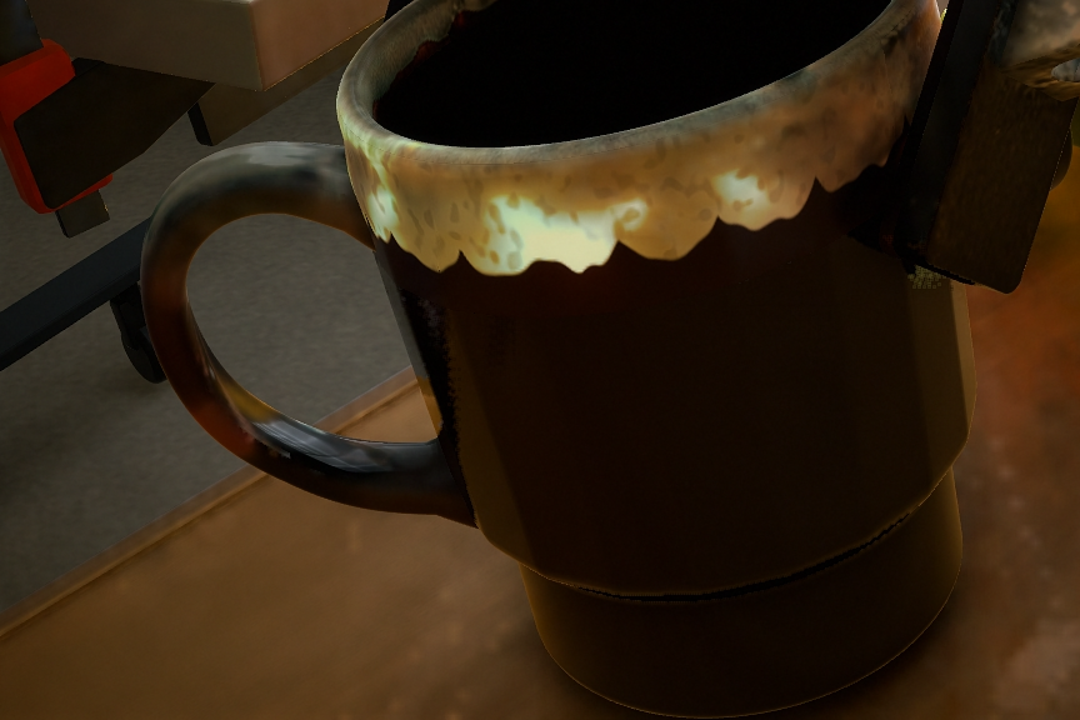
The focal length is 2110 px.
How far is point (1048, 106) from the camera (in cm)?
24.2
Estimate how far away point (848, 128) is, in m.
0.229
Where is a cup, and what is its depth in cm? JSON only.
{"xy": [625, 253], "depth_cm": 22.7}
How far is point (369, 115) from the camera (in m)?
0.246
